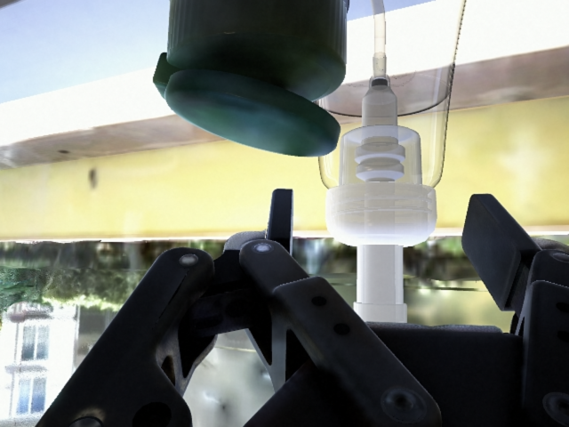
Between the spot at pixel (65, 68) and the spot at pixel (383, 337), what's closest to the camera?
the spot at pixel (383, 337)
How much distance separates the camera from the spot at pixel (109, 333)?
3.6 inches
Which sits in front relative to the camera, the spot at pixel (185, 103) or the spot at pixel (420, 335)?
the spot at pixel (185, 103)
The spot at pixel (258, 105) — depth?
2.5 inches
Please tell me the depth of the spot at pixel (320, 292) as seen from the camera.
3.8 inches
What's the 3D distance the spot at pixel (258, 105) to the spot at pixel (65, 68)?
13.4 inches
